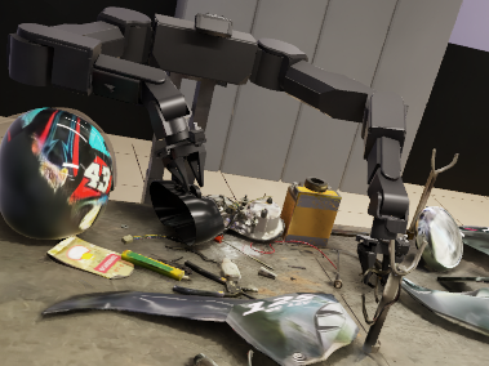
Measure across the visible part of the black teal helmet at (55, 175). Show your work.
Real span ≈ 26.2 cm
Edges: (38, 108), (71, 235)
Span in pixels = √((71 - 38)² + (235 - 108)²) = 131 px
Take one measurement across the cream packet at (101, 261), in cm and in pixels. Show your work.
Real span ≈ 15.8 cm
Edges: (55, 246), (132, 271)
Span in pixels = √((132 - 55)² + (271 - 246)²) = 81 px
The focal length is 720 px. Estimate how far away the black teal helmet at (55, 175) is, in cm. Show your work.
Depth = focal length · real span / span in pixels = 720 · 26.2 / 131 = 144.0 cm
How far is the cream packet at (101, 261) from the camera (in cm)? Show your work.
Depth = focal length · real span / span in pixels = 720 · 15.8 / 81 = 140.4 cm
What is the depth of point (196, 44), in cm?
182.2
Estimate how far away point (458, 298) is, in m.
1.56
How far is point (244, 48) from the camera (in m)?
1.85
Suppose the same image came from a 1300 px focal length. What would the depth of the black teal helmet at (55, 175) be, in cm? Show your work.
Depth = focal length · real span / span in pixels = 1300 · 26.2 / 131 = 260.0 cm
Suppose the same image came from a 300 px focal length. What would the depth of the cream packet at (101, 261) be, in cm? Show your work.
Depth = focal length · real span / span in pixels = 300 · 15.8 / 81 = 58.5 cm
